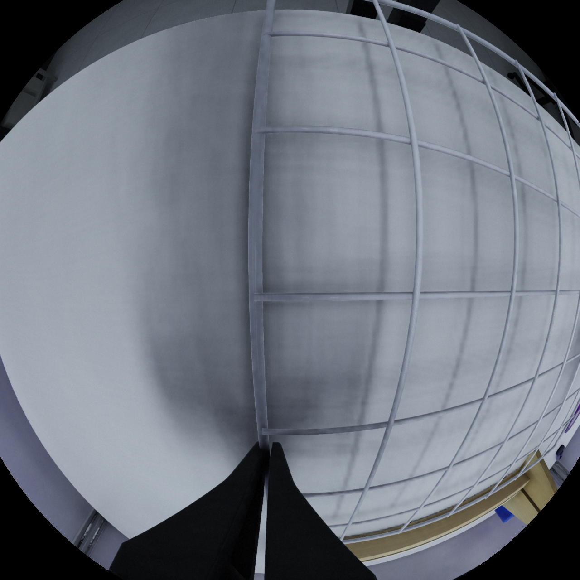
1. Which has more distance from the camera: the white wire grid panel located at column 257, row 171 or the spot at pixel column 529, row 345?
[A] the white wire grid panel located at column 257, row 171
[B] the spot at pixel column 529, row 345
[B]
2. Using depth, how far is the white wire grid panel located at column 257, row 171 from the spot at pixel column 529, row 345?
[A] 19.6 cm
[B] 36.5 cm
[A]
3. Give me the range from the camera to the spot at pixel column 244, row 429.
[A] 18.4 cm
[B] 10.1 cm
[B]
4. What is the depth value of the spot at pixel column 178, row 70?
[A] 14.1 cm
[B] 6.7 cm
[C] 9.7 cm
[B]
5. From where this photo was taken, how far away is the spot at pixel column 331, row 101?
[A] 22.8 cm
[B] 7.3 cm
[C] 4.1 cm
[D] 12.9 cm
[B]
